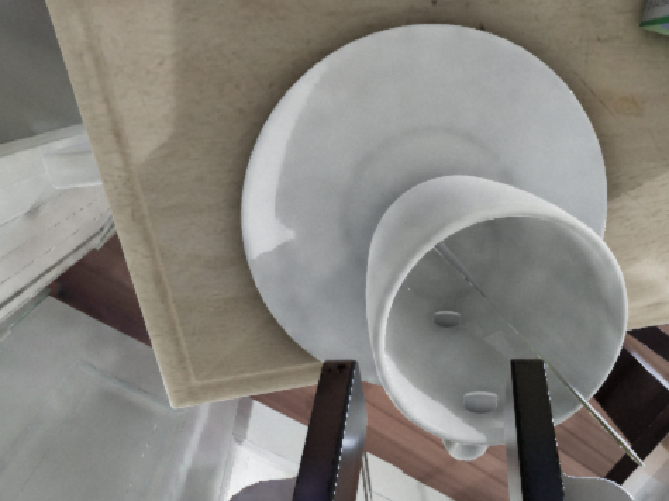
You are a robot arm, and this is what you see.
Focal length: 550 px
Work out how far the spot at <437, 292> is from the camera's viewpoint. Give it in centimeters. Roughly is fine. Don't use digits.

Twenty-nine centimetres.

Work out how much farther the spot at <393, 187> lies from the camera than the spot at <380, 363> does. Give it in centimeters. Roughly is fine. Don't use digits.

Nine centimetres.

The spot at <527, 308> is how far from the camera (centimeters)? Roughly is fine. Don't use digits.

Twenty-five centimetres.

Check the photo: how much farther is the spot at <110, 254> than the spot at <273, 141> (centimeters)? Roughly is fine. Don't use digits.

One hundred centimetres.

For the log: distance between the spot at <380, 363> and the spot at <110, 254> (centimeters)? Roughly is fine. Don't use digits.

One hundred sixteen centimetres.

